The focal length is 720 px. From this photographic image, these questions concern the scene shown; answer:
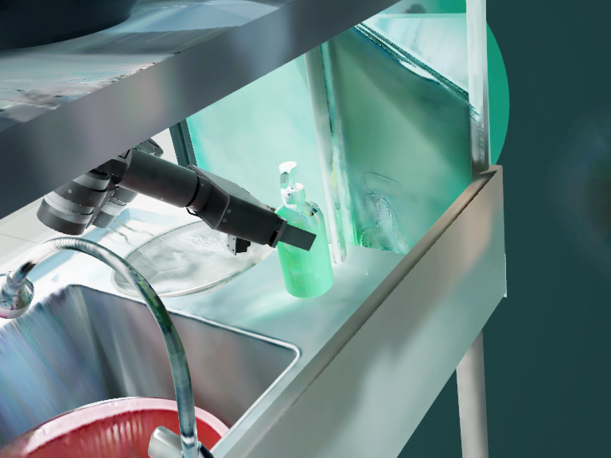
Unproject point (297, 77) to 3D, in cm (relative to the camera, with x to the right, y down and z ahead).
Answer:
(-1.1, -20.5, 98.0)

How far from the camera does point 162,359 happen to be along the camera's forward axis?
3.609ft

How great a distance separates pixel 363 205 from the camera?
1020 millimetres

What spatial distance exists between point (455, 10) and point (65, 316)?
0.751 meters

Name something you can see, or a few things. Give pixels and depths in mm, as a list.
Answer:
- tap spout [16,293]: 743 mm

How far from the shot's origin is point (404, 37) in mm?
860

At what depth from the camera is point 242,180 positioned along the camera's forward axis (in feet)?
3.734

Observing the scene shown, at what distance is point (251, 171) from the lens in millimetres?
1117

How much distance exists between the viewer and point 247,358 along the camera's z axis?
978 mm

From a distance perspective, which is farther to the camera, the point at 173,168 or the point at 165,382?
the point at 165,382

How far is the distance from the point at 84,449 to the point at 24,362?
0.544 feet

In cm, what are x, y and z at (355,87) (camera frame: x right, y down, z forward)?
(6.4, -18.2, 93.4)

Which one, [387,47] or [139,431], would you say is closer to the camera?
[387,47]

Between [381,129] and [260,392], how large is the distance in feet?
1.292

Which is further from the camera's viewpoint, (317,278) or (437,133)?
(317,278)

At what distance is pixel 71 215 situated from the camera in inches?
31.58

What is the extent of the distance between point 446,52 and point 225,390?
0.558 m

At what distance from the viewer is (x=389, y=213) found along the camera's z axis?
39.37 inches
